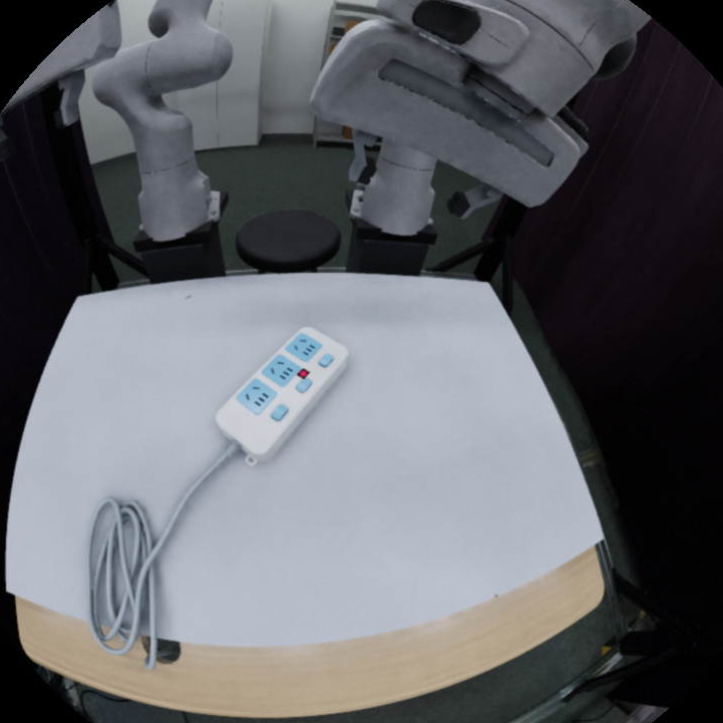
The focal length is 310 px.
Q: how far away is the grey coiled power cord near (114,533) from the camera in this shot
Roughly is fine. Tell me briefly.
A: Estimated at 21 cm.
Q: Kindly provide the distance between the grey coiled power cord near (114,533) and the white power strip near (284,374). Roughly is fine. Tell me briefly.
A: About 27 cm, straight-line.
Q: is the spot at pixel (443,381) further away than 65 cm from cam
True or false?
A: False
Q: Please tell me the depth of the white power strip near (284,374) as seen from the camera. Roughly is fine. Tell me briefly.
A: The white power strip near (284,374) sits about 34 cm away.
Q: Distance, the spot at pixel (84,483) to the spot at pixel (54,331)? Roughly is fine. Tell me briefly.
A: Approximately 135 cm.
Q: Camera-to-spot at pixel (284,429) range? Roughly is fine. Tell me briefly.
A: Maybe 30 cm.
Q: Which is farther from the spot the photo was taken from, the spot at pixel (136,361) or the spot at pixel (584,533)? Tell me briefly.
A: The spot at pixel (136,361) is farther.
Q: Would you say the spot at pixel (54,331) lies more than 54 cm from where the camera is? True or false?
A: True
